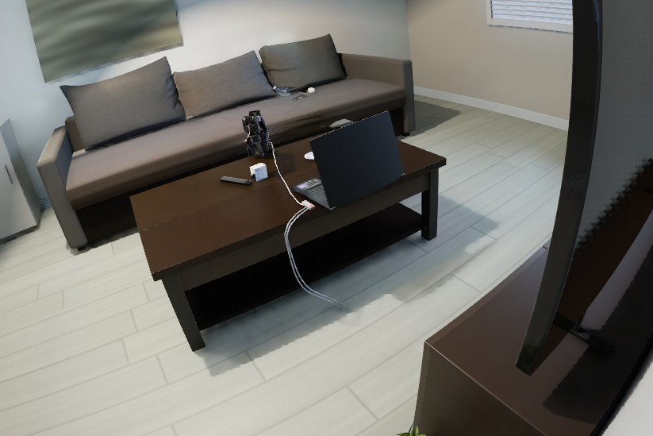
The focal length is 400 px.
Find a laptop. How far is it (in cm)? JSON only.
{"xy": [341, 166], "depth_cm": 131.4}
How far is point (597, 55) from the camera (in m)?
0.295
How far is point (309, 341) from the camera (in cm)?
134.2
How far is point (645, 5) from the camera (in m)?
0.357
